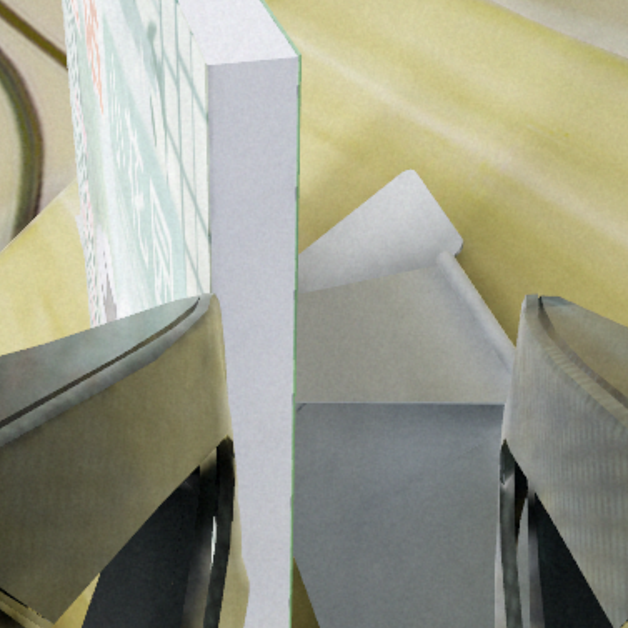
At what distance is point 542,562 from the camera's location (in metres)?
0.090

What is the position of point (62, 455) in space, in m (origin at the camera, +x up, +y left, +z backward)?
(-0.006, 0.011, -0.058)

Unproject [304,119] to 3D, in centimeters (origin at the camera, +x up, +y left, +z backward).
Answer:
(8.4, 0.4, -58.5)

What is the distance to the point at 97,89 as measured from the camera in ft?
0.906

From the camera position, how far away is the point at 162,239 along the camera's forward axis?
195 mm

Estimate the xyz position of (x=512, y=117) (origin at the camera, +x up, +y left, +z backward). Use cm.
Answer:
(7.3, -7.4, -49.7)

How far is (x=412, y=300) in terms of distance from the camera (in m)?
0.442

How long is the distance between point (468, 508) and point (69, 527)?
342mm

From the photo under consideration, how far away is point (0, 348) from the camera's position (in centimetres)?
62.2

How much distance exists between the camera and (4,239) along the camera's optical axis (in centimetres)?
68.9

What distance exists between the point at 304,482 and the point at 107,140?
0.662ft

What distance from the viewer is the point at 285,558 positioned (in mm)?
188

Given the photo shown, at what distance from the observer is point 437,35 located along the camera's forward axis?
0.562 metres

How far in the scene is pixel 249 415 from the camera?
0.171 m
